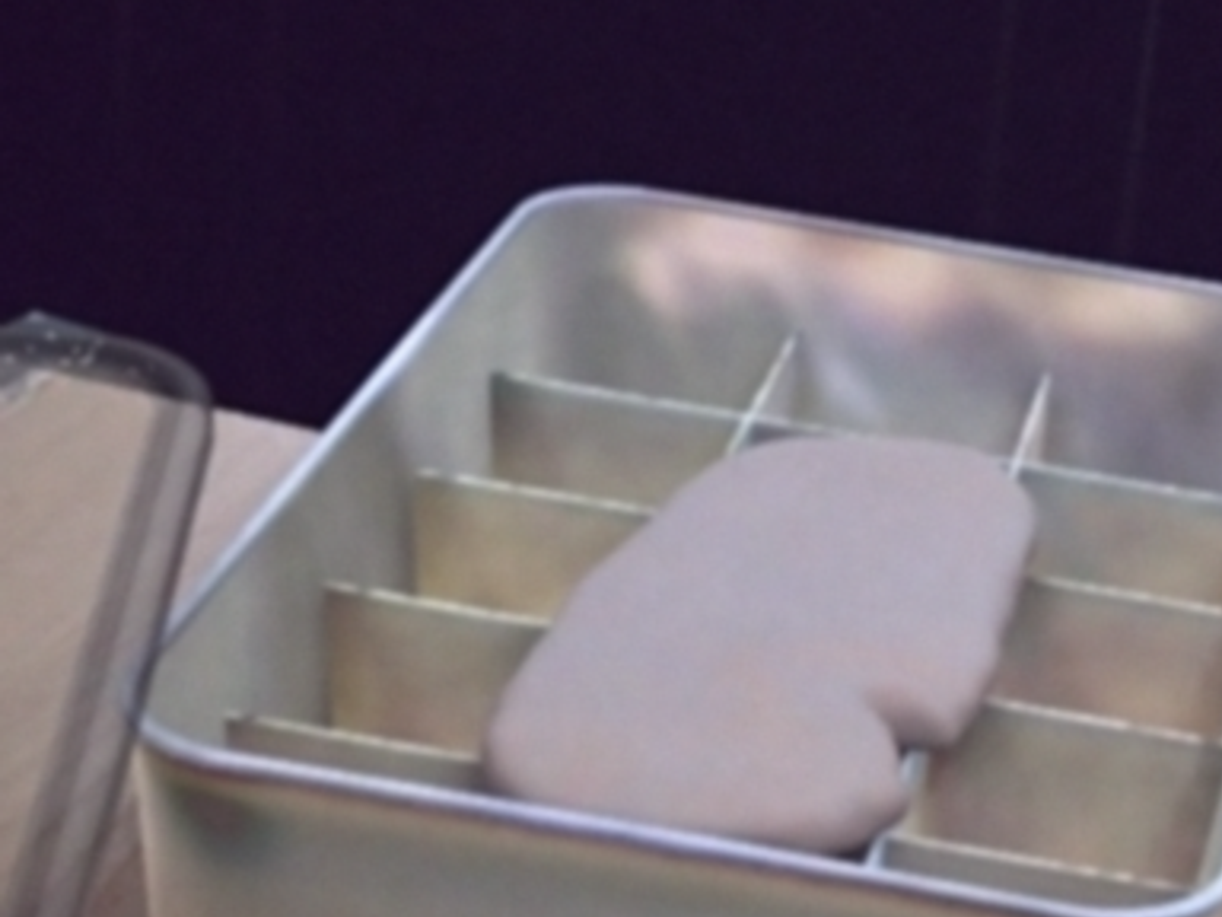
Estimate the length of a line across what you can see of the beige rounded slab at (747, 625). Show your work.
Physical size ≈ 8.7 cm
Edges: (570, 593), (999, 671)
Apparent size = √((999 - 570)² + (671 - 593)²) = 436 px
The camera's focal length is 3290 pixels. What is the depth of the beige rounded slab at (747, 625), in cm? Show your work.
Depth = focal length · physical size / apparent size = 3290 · 8.7 / 436 = 65.6 cm
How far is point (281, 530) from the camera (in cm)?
64.0
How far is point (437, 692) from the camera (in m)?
0.675
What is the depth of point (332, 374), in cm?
223.9
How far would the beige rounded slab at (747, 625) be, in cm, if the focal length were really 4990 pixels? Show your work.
Depth = focal length · physical size / apparent size = 4990 · 8.7 / 436 = 99.6 cm
